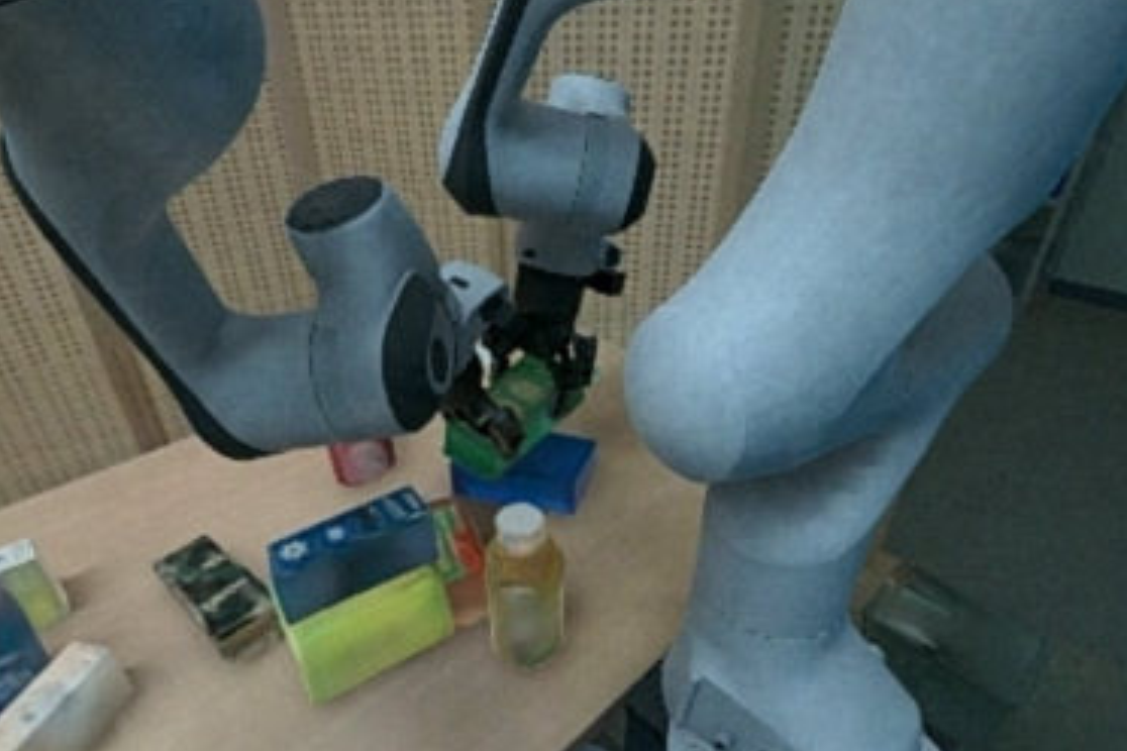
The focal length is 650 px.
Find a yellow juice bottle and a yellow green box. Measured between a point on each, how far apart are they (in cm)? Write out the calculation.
Yellow juice bottle: at (516, 595), depth ≈ 53.9 cm
Yellow green box: at (368, 625), depth ≈ 55.8 cm
Difference across the image ≈ 13.3 cm
Depth difference = 55.8 - 53.9 = 1.9 cm
Straight-line distance = √(difference across the image² + depth difference²) = √(13.3² + 1.9²) = 13.4 cm
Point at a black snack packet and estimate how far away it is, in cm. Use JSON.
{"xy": [210, 579], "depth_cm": 65.8}
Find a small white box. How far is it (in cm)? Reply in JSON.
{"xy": [74, 710], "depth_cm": 51.6}
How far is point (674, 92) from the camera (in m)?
1.149
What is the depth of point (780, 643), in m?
0.442
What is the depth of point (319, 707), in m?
0.565
